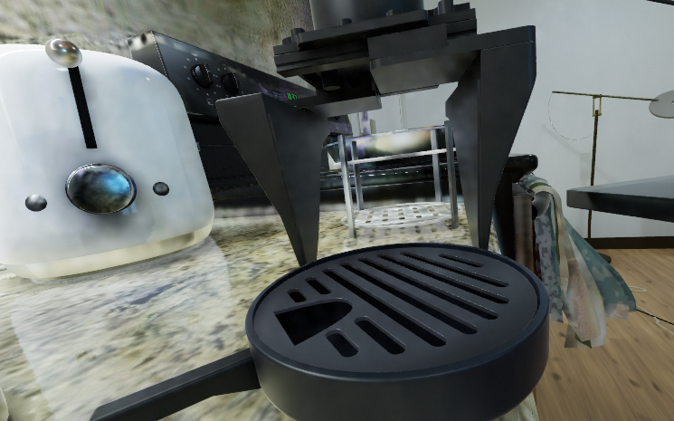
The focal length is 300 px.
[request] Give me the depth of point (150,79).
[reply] Around 0.31 m
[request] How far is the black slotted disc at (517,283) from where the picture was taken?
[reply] Around 0.08 m
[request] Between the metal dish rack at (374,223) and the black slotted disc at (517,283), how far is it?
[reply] Around 0.20 m
